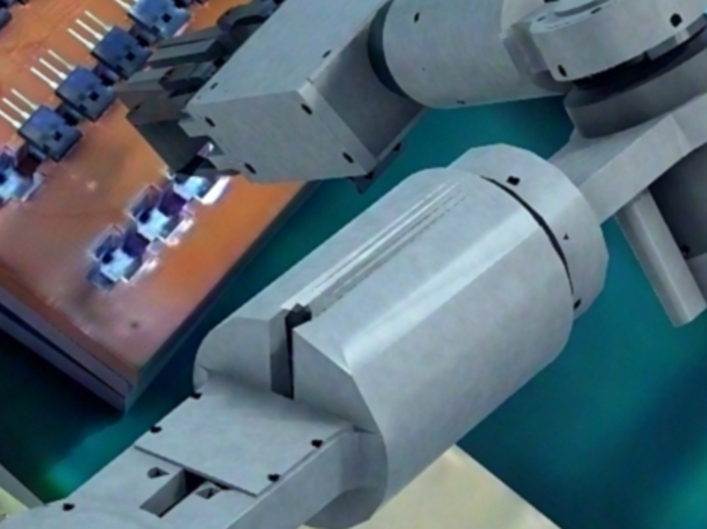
Operator: Measure the straight-line distance from point (370, 306) to the transistor located at (41, 130). Answer in m. No need to be exact. Answer in a sentence.
Robot: The 3D distance between point (370, 306) and the transistor located at (41, 130) comes to 0.5m.
Operator: Measure the straight-line distance from point (603, 130) to point (101, 329). Answer in m. No need to be exact. Answer in a sentence.
Robot: The 3D distance between point (603, 130) and point (101, 329) comes to 0.4m.
Operator: Measure the straight-line distance from point (83, 62) to point (380, 422). Answer in m. No need to be exact. Answer in a sentence.
Robot: The 3D distance between point (83, 62) and point (380, 422) comes to 0.5m.
